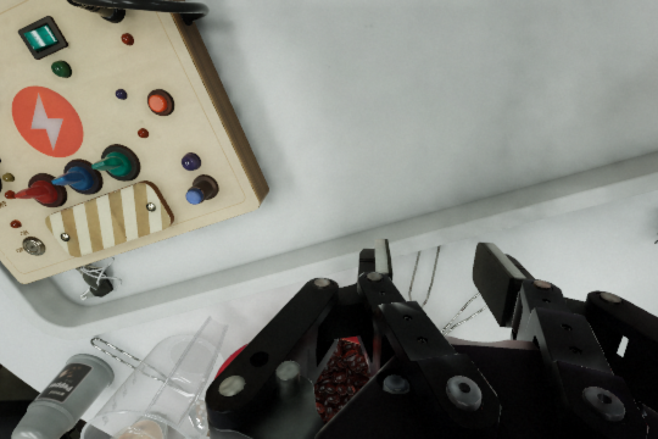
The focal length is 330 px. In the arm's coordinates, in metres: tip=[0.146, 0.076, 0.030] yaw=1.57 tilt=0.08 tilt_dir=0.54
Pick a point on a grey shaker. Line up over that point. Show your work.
Grey shaker: pixel (60, 409)
Where the gripper would land: (405, 201)
Offset right in the image ~ -0.274 m
Offset up in the image ~ -0.169 m
Image right, in the arm's axes = (cos(yaw), sin(yaw)) = (cos(1.57), sin(1.57)) = (0.001, 1.000)
Image up, in the arm's axes = (-sin(yaw), cos(yaw)) = (-1.000, 0.001)
Move = offset right * image right + offset up * image up = -0.274 * (0.001, 1.000) + (-0.169) * (-1.000, 0.001) = (0.169, -0.274) m
Goal = tip + move = (0.146, 0.076) + (0.169, -0.274) = (0.315, -0.198) m
Distance to move = sqrt(0.169**2 + (-0.274)**2) = 0.322 m
Lined up to begin with (within 0.02 m)? 0.322 >= 0.02, so no
